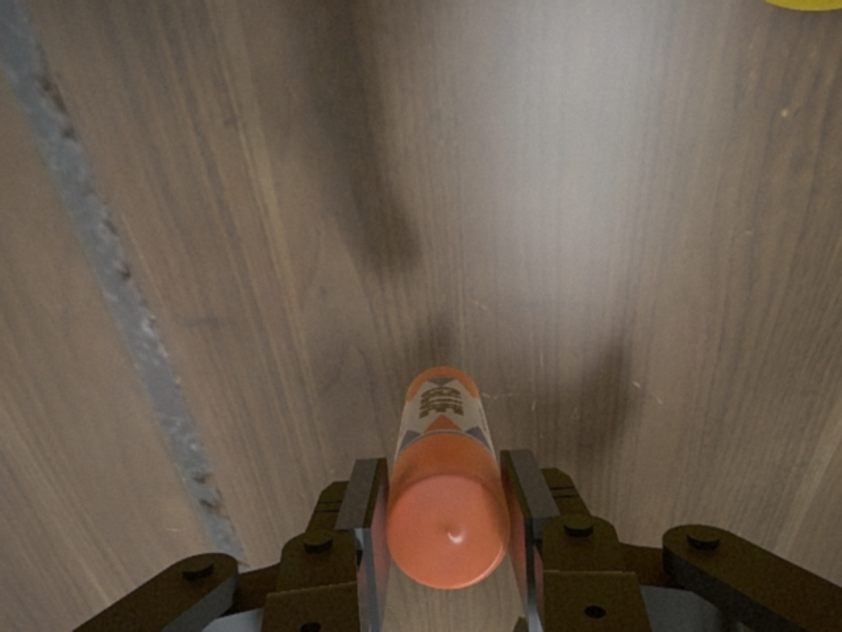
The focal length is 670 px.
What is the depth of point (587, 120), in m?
0.263
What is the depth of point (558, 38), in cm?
24.5
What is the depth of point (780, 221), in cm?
28.9
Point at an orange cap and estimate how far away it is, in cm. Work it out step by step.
Pixel: (446, 524)
Opposite edges: (447, 433), (447, 588)
Span in the image = 588 − 433 = 155 px
Real span ≈ 3.4 cm
Depth = focal length × real span ÷ span in the image = 670 × 3.4 ÷ 155 = 14.7 cm
